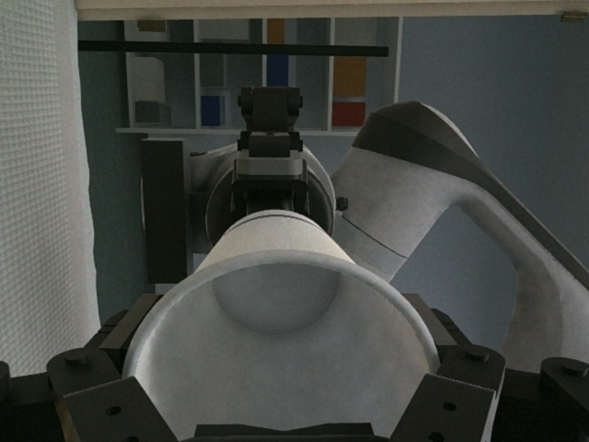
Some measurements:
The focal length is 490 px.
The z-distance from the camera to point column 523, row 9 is 28.9 in.
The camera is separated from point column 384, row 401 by 5.4 in.
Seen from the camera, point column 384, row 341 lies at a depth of 5.7 in.
